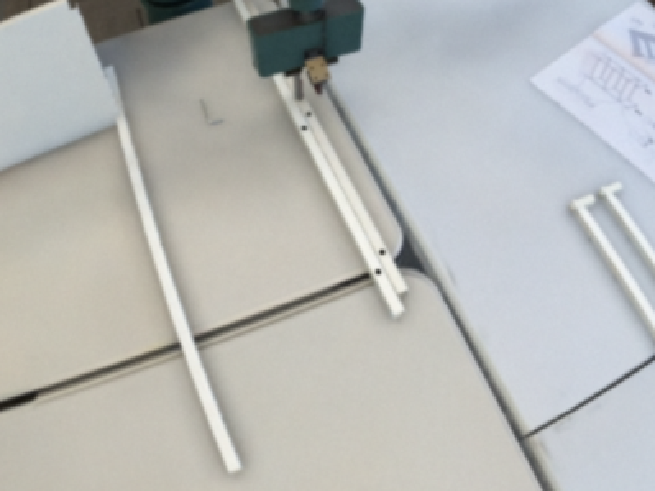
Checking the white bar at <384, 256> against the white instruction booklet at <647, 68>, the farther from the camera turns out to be the white instruction booklet.
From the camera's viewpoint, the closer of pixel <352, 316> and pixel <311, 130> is pixel <352, 316>.
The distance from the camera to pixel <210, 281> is 700 millimetres.
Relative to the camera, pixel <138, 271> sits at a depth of 706 millimetres.
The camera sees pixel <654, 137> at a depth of 805 millimetres.
